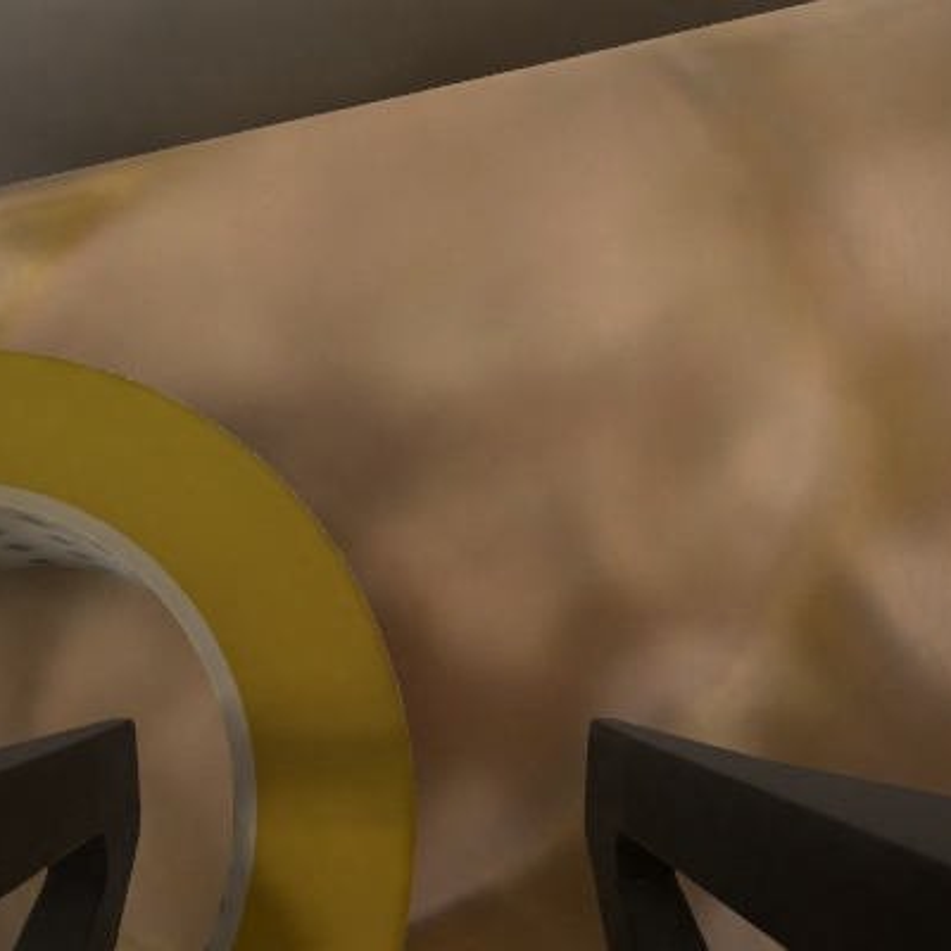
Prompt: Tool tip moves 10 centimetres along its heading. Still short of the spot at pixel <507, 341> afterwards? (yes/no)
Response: no

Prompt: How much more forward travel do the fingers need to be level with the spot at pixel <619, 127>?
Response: Roughly 9.7 centimetres ahead of the tips.

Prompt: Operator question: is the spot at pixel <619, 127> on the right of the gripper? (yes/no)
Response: yes

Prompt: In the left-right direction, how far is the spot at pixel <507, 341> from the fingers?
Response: Roughly 2.5 centimetres to the right.

